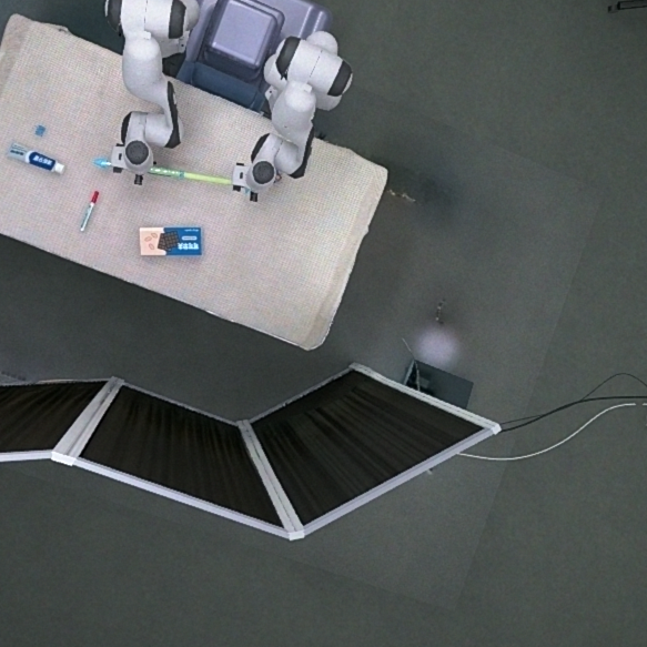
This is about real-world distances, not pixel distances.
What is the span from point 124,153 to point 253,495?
3.512ft

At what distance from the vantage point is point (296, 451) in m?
2.79

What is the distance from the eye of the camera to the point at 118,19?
2.21m

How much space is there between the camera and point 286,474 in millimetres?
2567

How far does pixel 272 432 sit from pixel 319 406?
0.21 meters

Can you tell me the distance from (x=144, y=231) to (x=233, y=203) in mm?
327

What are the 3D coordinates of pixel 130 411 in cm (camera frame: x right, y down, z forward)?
(-67.2, 30.5, 291.7)

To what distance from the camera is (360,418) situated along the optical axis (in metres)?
2.81

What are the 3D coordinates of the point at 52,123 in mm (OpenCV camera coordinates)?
(-921, -680, 2839)

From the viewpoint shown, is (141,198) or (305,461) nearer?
(305,461)

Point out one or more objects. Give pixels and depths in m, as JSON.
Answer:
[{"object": "folding screen", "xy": [351, 412], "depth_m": 2.957}]

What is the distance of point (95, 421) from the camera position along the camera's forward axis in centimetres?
244.2

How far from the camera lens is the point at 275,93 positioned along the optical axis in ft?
9.38

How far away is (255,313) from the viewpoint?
2983 mm

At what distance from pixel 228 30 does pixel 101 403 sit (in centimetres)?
135.3

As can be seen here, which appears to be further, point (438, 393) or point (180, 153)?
point (438, 393)

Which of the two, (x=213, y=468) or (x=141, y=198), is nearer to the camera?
(x=213, y=468)

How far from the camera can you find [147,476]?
2.03 m
